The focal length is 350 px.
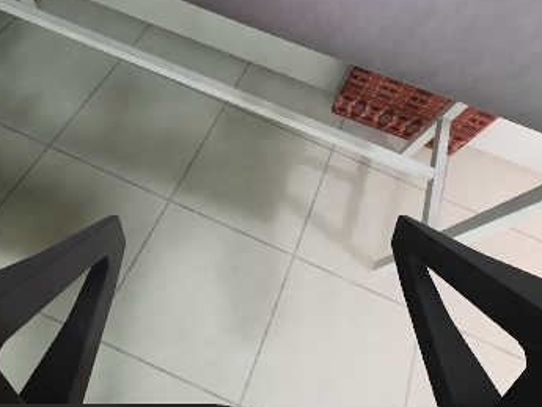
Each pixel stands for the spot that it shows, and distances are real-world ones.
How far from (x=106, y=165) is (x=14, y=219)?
0.272 m

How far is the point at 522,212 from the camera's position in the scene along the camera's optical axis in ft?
1.887

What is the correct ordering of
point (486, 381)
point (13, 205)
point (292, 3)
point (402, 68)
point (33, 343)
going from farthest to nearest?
point (13, 205) > point (33, 343) > point (402, 68) > point (292, 3) > point (486, 381)

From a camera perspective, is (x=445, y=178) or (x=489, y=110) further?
(x=445, y=178)

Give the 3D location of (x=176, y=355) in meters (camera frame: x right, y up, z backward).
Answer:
(-0.237, -0.373, -0.877)

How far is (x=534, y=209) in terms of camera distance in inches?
21.98

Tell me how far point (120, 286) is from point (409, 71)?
865mm

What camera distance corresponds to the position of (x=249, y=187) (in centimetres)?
107.8

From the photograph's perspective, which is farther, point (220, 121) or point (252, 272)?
point (220, 121)

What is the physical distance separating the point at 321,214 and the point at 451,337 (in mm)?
991

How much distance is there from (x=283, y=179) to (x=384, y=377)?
612mm

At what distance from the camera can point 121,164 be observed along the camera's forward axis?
1024 mm

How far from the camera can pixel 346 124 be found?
4.071 feet

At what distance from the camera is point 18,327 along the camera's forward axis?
0.073 meters

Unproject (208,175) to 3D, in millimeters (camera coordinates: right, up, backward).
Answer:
(-198, 94, -1067)

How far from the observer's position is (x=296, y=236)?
41.39 inches

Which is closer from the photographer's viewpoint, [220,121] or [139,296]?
[139,296]

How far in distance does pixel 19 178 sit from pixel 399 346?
3.814ft

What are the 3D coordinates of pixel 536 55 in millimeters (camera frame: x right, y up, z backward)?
(190, 107, -252)

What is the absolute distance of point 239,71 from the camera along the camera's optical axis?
48.73 inches

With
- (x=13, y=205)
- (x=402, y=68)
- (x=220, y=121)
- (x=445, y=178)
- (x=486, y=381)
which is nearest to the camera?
(x=486, y=381)

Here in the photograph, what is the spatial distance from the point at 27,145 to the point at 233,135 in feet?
2.027

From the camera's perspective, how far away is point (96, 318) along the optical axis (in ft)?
0.353
